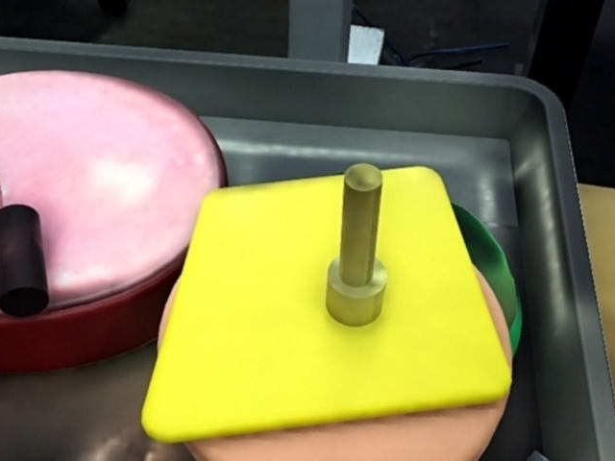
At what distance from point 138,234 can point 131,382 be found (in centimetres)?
4.2

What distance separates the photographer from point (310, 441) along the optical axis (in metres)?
0.19

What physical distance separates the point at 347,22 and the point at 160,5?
0.71m

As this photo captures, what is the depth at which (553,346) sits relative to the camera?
247mm

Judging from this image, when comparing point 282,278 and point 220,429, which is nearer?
point 220,429

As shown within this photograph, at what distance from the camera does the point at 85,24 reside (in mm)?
1457

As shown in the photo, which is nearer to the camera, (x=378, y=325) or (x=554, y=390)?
(x=378, y=325)

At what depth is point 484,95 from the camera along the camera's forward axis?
12.23 inches

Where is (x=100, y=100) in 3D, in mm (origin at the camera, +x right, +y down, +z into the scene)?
(-68, -43, 280)

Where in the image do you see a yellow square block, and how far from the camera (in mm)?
(354, 263), 191 mm

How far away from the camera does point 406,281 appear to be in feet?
0.70

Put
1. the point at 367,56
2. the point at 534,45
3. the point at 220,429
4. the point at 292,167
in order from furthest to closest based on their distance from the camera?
the point at 367,56 > the point at 534,45 > the point at 292,167 > the point at 220,429

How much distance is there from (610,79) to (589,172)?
23.2cm

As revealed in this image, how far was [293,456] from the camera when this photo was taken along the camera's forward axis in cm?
18.9

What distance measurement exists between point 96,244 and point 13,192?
0.111 feet

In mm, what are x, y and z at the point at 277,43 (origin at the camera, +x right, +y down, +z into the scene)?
(-51, -315, 1438)

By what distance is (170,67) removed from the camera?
1.027ft

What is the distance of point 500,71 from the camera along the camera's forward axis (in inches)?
55.41
